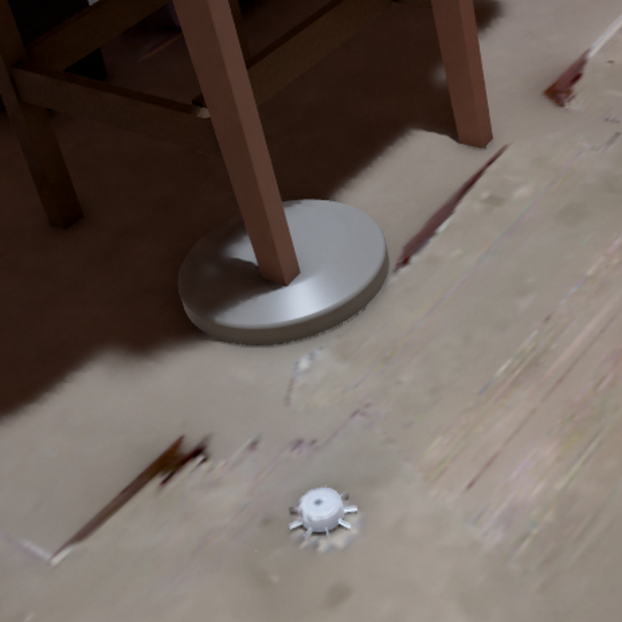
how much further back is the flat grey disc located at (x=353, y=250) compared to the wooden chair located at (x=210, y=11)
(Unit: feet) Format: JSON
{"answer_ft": 0.7}
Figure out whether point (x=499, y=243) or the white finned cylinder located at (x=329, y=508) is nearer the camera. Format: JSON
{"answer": "white finned cylinder located at (x=329, y=508)"}
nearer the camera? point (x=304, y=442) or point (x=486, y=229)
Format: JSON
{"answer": "point (x=304, y=442)"}
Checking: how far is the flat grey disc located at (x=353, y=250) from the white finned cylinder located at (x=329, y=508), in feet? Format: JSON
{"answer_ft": 1.1}
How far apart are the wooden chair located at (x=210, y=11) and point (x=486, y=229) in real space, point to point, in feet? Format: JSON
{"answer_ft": 1.3}
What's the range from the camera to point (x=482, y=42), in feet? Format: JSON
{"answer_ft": 5.4}
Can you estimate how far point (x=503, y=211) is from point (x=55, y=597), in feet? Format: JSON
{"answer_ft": 2.0}
